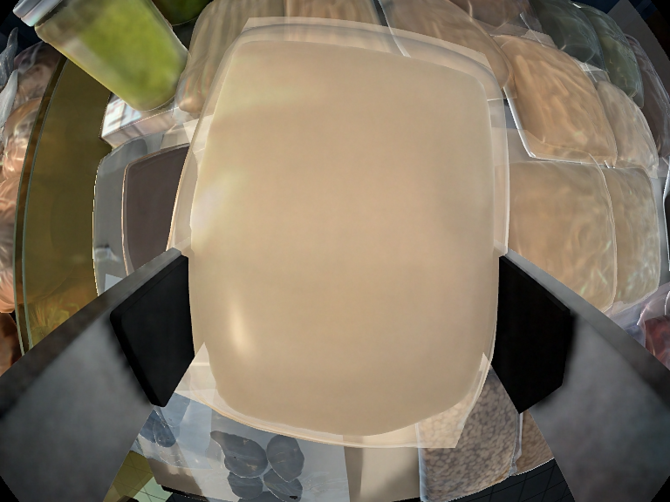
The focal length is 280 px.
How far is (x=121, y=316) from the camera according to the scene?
0.034 metres

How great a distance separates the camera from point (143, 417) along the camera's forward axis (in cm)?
3.8

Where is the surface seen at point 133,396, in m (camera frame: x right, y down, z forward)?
(-0.037, 0.027, 0.036)

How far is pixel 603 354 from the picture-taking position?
25 mm

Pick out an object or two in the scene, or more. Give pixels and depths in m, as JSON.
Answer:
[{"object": "cream vacuum-sealed bag", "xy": [344, 151], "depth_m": 0.055}, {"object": "dark green food pack", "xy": [559, 33], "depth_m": 0.142}, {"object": "tan food pack", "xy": [558, 93], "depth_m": 0.138}]

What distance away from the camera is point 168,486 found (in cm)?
16.0

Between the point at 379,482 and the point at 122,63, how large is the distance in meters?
0.332

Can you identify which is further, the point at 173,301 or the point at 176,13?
the point at 176,13

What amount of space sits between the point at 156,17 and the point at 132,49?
1.07 inches

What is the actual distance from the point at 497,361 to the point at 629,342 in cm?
3.3

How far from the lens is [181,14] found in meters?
0.151

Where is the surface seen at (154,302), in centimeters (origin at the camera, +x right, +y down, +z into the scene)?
(-3.4, 1.0, 4.4)

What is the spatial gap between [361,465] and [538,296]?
0.191 metres

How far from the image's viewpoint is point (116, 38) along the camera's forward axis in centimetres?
8.4

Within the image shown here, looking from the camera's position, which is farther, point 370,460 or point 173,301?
point 370,460

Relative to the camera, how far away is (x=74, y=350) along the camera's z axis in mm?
25

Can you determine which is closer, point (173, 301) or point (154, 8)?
point (173, 301)

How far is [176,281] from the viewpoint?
0.171 ft
